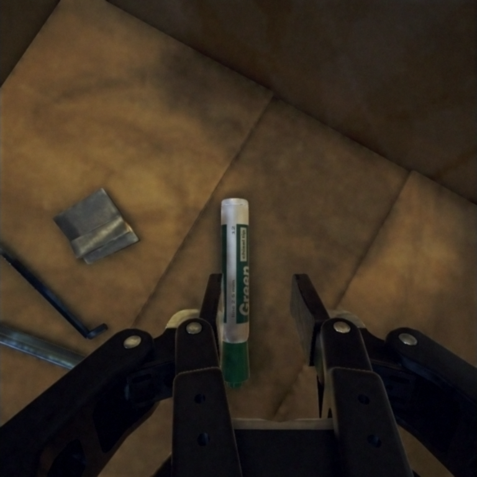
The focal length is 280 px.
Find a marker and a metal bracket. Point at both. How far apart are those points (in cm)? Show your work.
Marker: at (240, 288), depth ~ 17.2 cm
Metal bracket: at (93, 228), depth ~ 18.2 cm
Difference in the image plane ~ 10.4 cm
Depth difference = 18.2 - 17.2 = 1.0 cm
Total distance = sqrt(difference in the image plane**2 + depth difference**2) = sqrt(10.4**2 + 1.0**2) = 10.4 cm
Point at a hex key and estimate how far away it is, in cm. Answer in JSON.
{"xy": [79, 327], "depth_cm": 17.6}
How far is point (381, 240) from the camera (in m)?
0.189
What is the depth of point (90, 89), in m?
0.195
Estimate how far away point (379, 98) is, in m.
0.152
